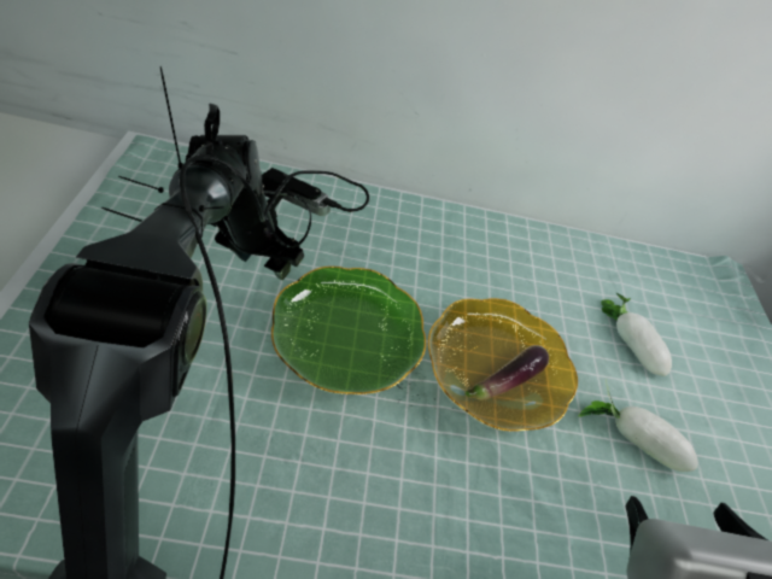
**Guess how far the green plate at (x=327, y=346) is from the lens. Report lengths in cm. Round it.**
82

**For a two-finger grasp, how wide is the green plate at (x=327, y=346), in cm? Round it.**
24

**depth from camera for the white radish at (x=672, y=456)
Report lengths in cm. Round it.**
77

